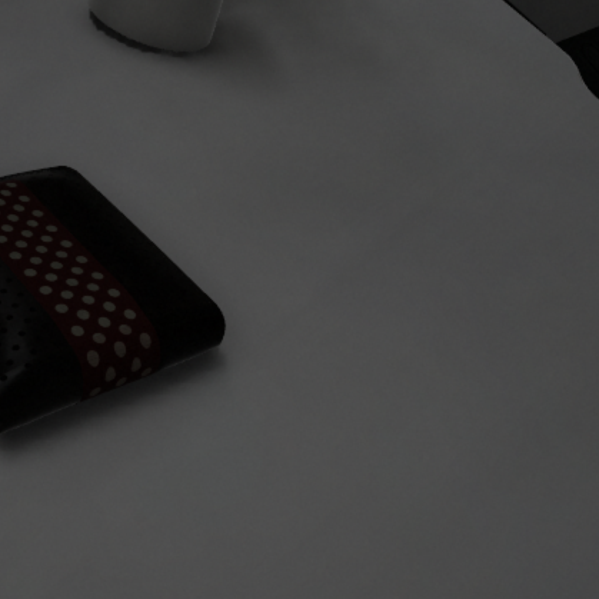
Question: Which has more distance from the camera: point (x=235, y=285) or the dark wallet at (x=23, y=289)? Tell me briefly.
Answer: Point (x=235, y=285), it's more distant.

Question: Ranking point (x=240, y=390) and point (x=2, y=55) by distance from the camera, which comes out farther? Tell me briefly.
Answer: Probably point (x=2, y=55).

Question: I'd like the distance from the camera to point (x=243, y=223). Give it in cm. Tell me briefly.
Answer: Close to 34.5 cm.

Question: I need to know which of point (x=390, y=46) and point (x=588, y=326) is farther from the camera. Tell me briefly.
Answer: Point (x=390, y=46) is more distant.

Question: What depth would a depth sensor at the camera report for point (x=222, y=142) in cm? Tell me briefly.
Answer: Looks like 39.6 cm.

